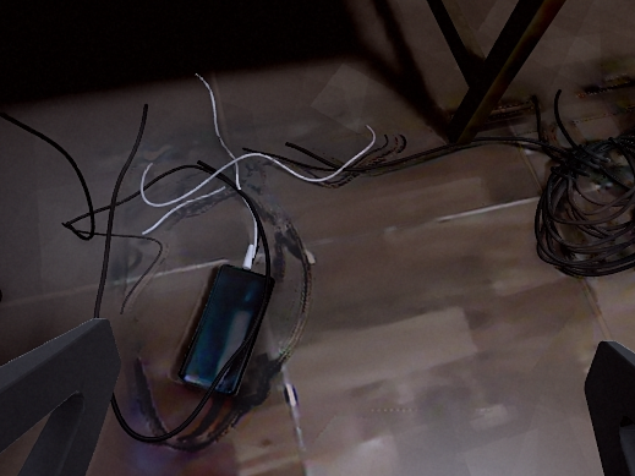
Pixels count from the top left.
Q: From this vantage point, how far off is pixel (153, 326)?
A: 59.5 cm
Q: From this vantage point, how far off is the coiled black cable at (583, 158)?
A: 71.6 cm
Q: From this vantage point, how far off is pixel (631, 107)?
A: 80.2 cm
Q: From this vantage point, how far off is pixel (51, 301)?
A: 59.4 cm
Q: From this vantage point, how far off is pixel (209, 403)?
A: 56.9 cm
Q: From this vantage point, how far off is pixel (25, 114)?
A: 68.2 cm
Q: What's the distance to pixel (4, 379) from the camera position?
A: 8.3 cm
